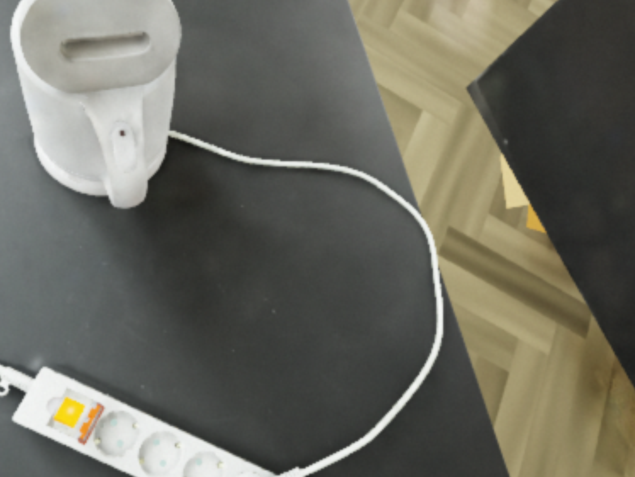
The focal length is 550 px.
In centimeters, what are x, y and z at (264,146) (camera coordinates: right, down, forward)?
(-6.3, -10.7, 63.5)

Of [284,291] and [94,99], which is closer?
[94,99]

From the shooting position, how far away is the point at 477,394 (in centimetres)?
63.7

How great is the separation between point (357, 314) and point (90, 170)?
317 millimetres

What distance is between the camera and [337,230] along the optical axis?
0.636m

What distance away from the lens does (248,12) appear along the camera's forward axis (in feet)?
2.232

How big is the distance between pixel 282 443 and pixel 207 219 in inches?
9.54

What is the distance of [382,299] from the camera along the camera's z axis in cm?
63.1

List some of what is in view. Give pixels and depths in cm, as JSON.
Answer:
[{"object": "white electric kettle", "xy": [63, 29], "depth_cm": 33.8}, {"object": "white power strip", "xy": [148, 442], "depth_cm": 48.9}]

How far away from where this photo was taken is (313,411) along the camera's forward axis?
0.570 metres

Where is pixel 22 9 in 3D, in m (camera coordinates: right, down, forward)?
(-0.184, -0.143, 0.327)

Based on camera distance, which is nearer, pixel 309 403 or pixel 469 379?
pixel 309 403

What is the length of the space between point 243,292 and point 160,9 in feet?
1.010

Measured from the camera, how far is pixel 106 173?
50.7 centimetres

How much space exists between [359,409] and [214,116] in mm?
362

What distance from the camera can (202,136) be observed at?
2.013 feet

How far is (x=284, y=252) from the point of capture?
607 millimetres

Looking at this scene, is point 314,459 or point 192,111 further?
point 192,111
